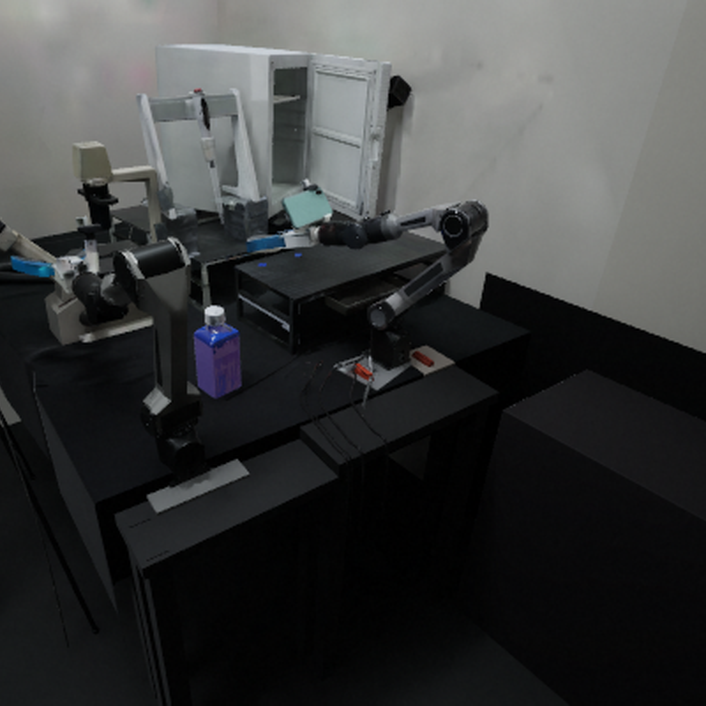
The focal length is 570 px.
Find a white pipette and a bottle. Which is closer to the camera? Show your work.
White pipette: at (207, 150), depth ~ 143.7 cm
Bottle: at (219, 378), depth ~ 119.2 cm
Comparison: 119.2 < 143.7
Answer: bottle
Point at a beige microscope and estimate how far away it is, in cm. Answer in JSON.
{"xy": [97, 172], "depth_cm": 128.1}
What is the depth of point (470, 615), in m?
1.581
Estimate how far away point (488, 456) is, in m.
1.783
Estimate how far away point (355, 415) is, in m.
1.186
